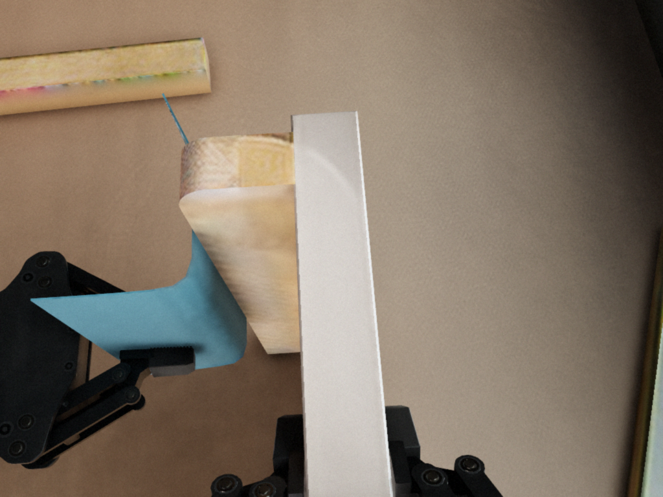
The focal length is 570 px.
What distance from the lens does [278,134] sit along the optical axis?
0.177 meters

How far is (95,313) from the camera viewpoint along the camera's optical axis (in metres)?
0.205

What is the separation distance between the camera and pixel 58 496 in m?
0.354

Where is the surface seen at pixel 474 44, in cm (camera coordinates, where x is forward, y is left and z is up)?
(50.4, -12.6, 18.0)

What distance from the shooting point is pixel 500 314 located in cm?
41.0

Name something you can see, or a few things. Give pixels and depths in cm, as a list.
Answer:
- light wooden stick (127,68): 44.3 cm

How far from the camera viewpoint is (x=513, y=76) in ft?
1.614

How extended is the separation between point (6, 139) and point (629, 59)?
1.726ft

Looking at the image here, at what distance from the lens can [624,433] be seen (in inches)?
15.04

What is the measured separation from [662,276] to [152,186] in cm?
38.3

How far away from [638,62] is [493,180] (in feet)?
0.613

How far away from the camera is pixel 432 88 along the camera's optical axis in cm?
48.4

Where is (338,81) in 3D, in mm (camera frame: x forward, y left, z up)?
(483, -6, 141)

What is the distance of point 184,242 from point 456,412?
0.227 m

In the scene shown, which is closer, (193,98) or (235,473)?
(235,473)

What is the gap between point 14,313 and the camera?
9.56 inches

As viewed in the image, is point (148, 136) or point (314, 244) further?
point (148, 136)

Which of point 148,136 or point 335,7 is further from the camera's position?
point 335,7
